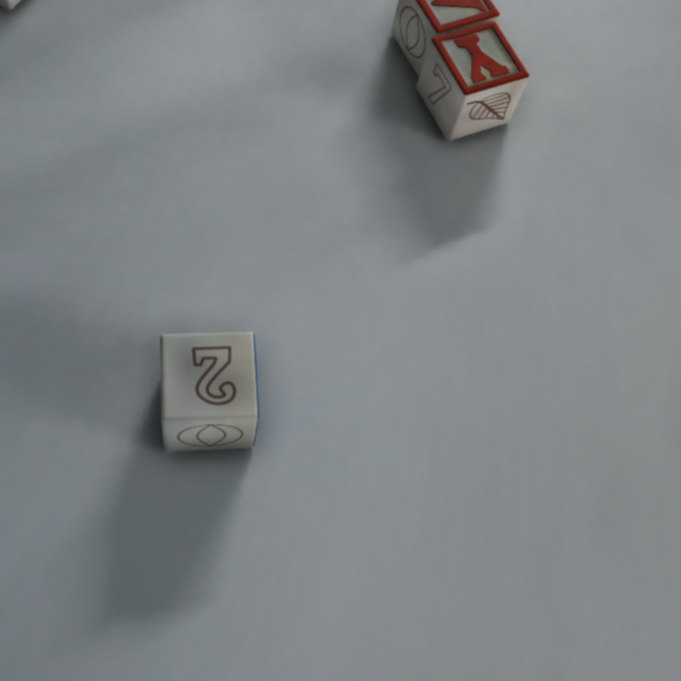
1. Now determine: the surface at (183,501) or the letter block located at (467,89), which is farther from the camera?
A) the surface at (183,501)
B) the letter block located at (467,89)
B
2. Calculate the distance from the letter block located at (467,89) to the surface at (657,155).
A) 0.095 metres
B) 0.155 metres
A
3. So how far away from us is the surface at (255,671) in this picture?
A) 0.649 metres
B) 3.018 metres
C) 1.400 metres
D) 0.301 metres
D
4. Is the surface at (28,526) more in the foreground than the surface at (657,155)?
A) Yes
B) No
A
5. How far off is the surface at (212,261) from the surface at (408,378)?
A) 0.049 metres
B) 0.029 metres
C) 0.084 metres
C
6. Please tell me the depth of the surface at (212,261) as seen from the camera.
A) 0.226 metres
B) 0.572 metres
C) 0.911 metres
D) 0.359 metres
D
